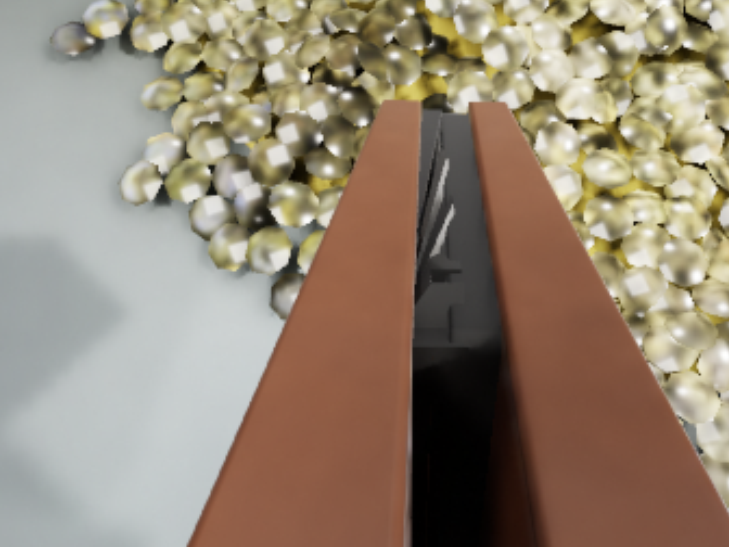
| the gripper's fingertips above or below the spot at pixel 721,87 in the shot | below |
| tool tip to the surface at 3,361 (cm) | 14.2 |
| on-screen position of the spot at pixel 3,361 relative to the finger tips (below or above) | below |
